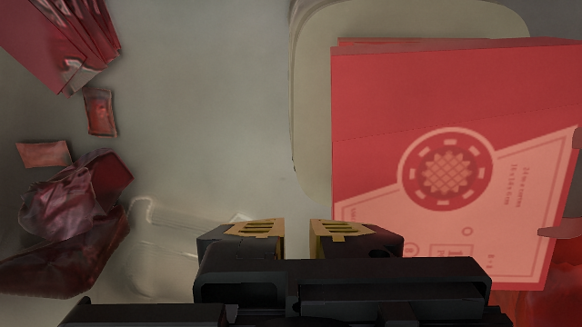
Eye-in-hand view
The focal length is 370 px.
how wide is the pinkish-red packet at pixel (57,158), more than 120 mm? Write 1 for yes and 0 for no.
0

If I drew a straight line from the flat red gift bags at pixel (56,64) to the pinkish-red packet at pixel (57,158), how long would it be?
199 mm

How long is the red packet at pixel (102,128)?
Looks like 99 mm.

